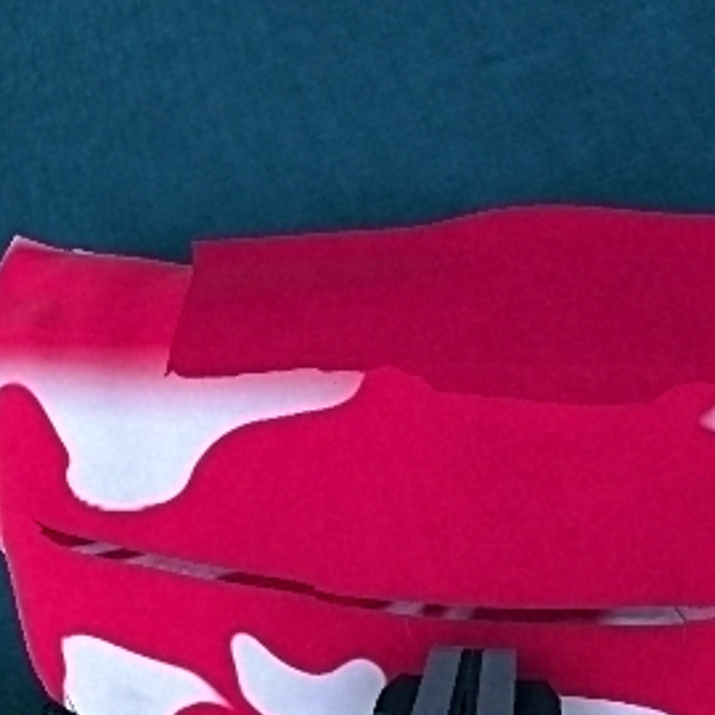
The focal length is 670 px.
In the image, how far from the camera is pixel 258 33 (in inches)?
8.30

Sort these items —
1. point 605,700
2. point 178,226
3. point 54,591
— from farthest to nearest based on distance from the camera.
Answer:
1. point 178,226
2. point 54,591
3. point 605,700

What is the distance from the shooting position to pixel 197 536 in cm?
12.8

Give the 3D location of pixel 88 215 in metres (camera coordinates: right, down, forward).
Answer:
(-0.105, -0.049, 0.243)

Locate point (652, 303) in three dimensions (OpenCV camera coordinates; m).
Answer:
(0.058, -0.010, 0.123)

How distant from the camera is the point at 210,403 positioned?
0.454 ft

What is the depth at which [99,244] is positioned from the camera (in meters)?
0.244

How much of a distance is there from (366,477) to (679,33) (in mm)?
162

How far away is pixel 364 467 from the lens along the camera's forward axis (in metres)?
0.124

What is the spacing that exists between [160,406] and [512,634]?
0.083 m

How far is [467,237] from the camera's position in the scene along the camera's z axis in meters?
0.151

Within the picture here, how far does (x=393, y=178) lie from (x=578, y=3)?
0.266ft

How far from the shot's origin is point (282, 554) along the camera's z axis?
0.401 feet

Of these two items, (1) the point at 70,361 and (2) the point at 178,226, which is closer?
(1) the point at 70,361

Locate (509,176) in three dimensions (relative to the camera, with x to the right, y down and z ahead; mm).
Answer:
(46, -55, 197)

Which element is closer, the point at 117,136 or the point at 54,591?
the point at 54,591

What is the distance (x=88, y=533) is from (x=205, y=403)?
0.038 metres

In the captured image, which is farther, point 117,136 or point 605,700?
point 117,136

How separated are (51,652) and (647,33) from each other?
23.5 cm

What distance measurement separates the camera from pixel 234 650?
0.125 m

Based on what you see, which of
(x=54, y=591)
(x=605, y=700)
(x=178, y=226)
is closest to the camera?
(x=605, y=700)

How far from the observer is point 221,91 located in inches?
8.60

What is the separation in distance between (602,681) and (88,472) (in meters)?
0.109
